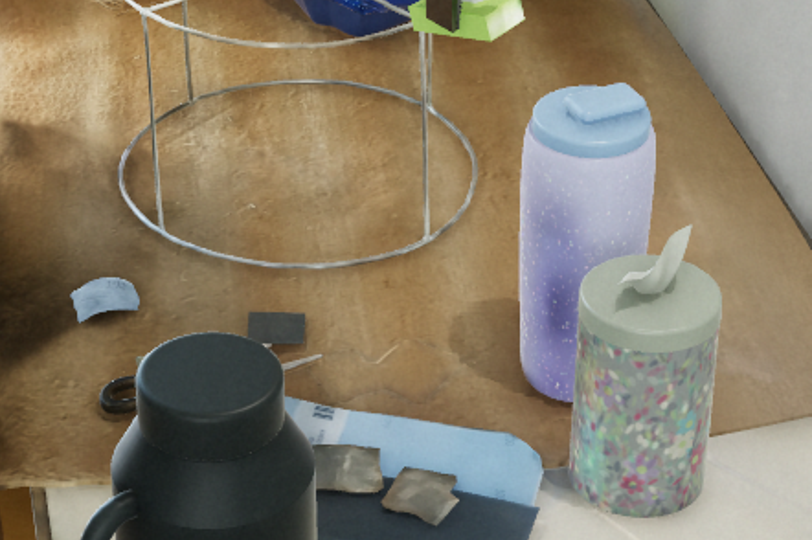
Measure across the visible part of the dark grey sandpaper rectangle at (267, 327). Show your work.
Actual size ~ 4.4 cm
Endpoints: (248, 327), (304, 327)
Size in pixels = 304 - 248 = 56 px
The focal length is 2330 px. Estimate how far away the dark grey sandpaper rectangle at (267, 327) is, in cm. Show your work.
Depth = focal length * actual size / size in pixels = 2330 * 4.4 / 56 = 183.1 cm
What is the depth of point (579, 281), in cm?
167.3
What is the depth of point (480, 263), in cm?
190.9
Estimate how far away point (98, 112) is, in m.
2.139
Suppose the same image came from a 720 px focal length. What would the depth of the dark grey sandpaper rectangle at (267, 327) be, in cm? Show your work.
Depth = focal length * actual size / size in pixels = 720 * 4.4 / 56 = 56.6 cm
